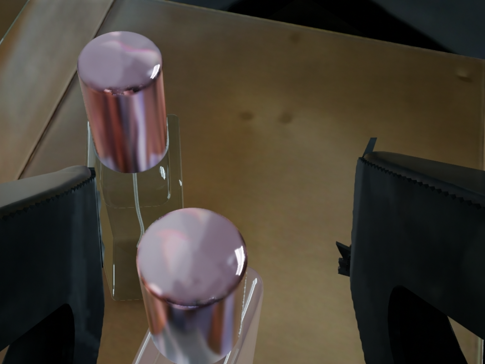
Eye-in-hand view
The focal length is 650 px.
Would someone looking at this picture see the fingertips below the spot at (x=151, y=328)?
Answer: no
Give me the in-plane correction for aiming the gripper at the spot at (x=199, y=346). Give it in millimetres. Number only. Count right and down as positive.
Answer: (-5, 43)
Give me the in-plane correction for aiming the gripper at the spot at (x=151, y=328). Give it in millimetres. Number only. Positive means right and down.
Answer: (-14, 43)
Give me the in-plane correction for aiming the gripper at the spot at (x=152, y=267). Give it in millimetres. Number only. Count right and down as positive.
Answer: (-12, 23)
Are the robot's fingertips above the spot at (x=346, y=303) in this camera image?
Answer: yes
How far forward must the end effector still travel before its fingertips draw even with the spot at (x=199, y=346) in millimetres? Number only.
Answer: 24
